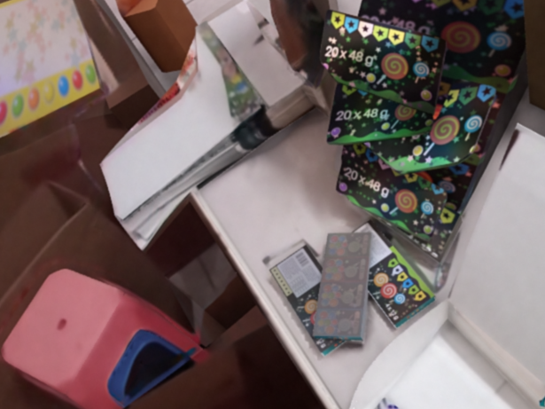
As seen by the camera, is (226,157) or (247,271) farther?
(226,157)

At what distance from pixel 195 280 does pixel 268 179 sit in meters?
0.561

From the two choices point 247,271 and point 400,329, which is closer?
point 400,329

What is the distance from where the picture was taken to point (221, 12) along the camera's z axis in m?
1.504

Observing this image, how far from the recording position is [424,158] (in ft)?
3.187

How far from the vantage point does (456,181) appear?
40.04 inches

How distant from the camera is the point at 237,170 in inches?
50.44

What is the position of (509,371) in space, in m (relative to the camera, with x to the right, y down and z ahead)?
(0.323, 0.228, 0.812)

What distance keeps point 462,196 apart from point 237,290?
0.956m

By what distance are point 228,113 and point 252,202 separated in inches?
8.32

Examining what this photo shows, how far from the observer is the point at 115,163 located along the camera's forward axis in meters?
1.391

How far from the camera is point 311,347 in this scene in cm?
99.6

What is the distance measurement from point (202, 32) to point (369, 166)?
0.623m

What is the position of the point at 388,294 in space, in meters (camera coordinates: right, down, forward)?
(0.187, 0.144, 0.974)

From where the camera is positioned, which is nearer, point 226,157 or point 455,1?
point 455,1

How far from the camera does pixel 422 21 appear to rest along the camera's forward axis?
44.93 inches

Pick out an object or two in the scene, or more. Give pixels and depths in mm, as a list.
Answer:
- flat black candy package (390, 292): 975 mm
- flat rectangular packet (354, 256): 1024 mm
- stacked display box (436, 150): 965 mm
- black candy carton (411, 66): 972 mm

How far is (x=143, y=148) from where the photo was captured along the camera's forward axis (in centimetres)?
137.3
